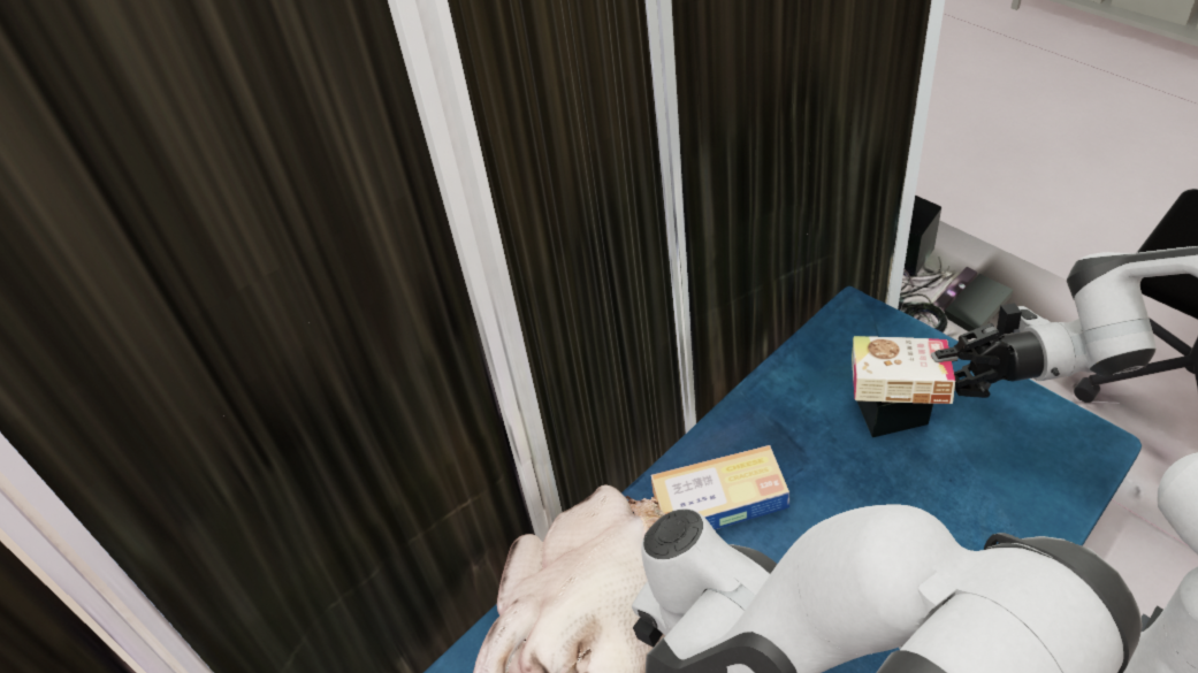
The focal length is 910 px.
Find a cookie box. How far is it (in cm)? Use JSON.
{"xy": [902, 367], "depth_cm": 139.9}
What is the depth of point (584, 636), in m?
1.195
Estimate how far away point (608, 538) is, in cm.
128.8
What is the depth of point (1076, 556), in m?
0.649
